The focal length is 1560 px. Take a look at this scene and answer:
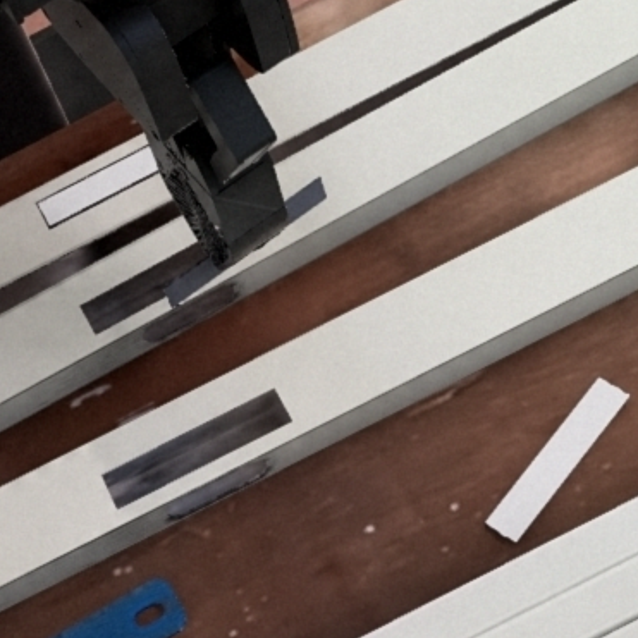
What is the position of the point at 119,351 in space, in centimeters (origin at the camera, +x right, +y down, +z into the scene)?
(-8.3, 1.4, 65.1)

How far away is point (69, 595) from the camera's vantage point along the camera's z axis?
0.608 metres

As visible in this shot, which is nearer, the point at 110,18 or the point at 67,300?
the point at 110,18

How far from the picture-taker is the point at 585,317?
2.088ft

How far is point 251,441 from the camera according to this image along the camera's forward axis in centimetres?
63.0

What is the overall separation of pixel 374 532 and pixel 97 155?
23.2 cm

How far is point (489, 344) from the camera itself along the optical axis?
619 millimetres

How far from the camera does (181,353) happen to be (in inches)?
25.89

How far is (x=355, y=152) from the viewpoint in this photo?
0.673 metres

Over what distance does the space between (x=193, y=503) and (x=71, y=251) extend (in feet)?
0.418

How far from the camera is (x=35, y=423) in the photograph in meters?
0.651

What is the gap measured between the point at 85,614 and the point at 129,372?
108 mm

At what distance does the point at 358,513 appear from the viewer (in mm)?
608

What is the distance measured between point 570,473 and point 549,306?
6.6 cm

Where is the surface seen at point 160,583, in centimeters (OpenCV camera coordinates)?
(-6.2, 10.3, 60.3)

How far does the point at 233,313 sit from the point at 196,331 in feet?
0.056

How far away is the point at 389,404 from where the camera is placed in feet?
2.037

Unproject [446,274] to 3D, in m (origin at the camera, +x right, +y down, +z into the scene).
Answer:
(0.051, -0.018, 0.634)

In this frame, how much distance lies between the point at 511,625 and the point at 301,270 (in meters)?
0.198
